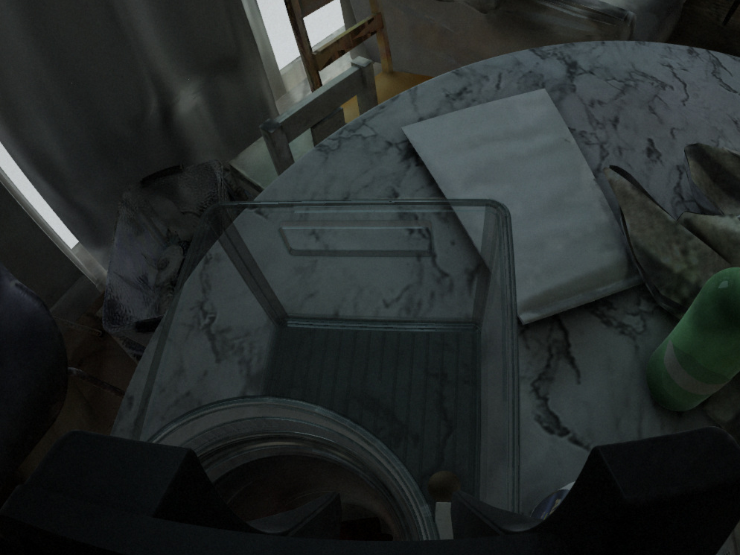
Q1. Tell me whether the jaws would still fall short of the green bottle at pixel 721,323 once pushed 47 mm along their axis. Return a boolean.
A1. True

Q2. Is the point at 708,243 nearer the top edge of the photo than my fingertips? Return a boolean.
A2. True.

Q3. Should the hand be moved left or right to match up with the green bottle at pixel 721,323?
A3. Right.

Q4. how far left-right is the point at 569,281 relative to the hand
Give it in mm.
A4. Right by 118 mm.

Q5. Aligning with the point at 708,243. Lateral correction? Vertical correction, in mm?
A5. Right by 216 mm and up by 30 mm.

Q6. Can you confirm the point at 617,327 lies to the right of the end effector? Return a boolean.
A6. True

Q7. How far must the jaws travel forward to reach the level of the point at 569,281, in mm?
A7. 177 mm.

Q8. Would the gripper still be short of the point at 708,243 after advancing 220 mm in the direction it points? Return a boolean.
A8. False

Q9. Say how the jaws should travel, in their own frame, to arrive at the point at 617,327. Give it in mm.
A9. Right by 153 mm, down by 31 mm and forward by 158 mm.

